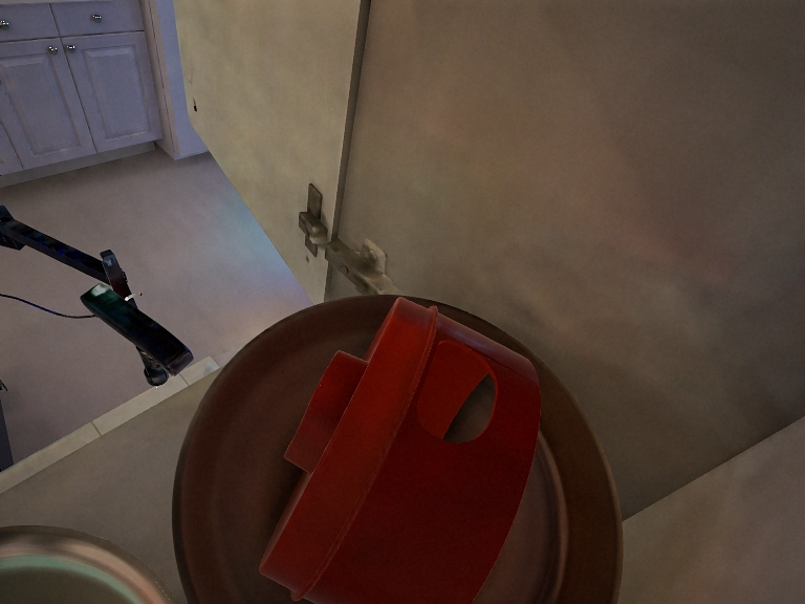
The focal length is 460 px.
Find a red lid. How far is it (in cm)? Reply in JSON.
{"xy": [391, 492], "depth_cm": 13.3}
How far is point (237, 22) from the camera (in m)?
0.388
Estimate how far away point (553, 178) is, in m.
0.222
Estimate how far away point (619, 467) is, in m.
0.273
